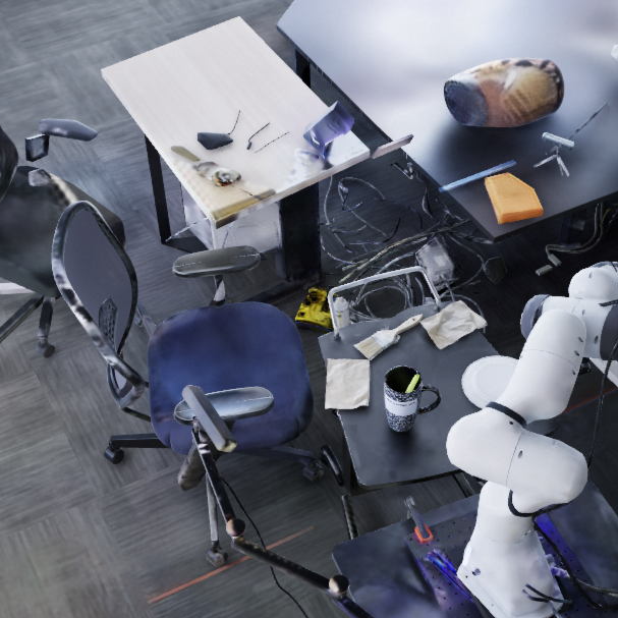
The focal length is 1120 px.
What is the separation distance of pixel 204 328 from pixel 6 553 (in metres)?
0.88

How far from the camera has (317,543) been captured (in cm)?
327.1

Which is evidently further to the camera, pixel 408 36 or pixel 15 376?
pixel 408 36

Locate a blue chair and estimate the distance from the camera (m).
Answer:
(213, 357), 3.169 m

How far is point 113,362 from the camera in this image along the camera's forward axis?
2.72 m

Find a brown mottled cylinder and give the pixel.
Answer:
[501, 87]

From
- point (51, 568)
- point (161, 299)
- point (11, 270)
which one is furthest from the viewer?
point (161, 299)

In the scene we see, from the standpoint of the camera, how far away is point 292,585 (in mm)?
3172

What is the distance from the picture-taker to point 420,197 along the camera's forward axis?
172.57 inches

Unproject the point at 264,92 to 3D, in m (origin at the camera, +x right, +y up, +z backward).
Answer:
(-0.144, 0.698, -3.609)

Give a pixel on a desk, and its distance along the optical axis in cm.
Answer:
(188, 80), 366.4 cm

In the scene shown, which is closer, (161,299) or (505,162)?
(505,162)

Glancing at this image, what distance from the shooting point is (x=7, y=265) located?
3503mm

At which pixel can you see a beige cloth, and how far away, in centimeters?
(449, 329), 289.3 centimeters

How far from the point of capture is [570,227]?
4.06 m

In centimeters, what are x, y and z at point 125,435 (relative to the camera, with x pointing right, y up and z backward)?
(-55.8, -38.4, -341.3)

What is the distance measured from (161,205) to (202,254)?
2.521 ft

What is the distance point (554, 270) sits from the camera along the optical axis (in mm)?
4068

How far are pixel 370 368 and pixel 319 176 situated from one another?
0.74 m

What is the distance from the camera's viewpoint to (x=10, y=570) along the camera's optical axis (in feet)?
10.60

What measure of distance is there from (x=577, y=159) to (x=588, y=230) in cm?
62.4
